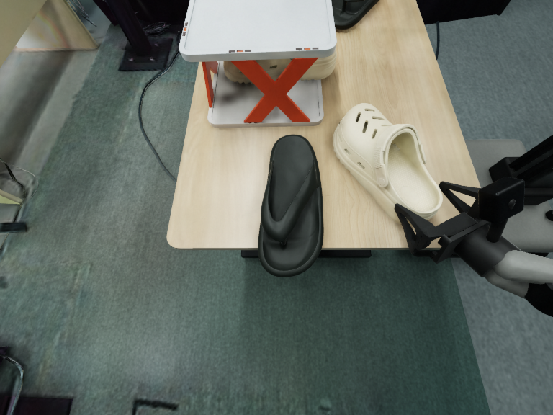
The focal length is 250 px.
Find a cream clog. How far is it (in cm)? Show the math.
Position in the image: (399, 184)
Edge pixels: (347, 111), (437, 212)
Apparent span = sqrt((437 - 347)^2 + (212 - 111)^2) = 135 px
Physical span ≈ 24.2 cm
Distance = focal length * physical span / apparent span = 250 * 24.2 / 135 = 44.8 cm
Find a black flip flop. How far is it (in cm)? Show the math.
Position in the image: (300, 194)
Edge pixels: (262, 203), (323, 208)
Apparent span = sqrt((323 - 262)^2 + (208 - 203)^2) = 61 px
Physical span ≈ 11.3 cm
Distance = focal length * physical span / apparent span = 250 * 11.3 / 61 = 46.3 cm
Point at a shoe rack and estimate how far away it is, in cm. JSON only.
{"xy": [283, 19], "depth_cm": 43.3}
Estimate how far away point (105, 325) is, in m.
0.99
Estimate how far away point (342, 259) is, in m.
1.06
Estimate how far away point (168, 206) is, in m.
1.19
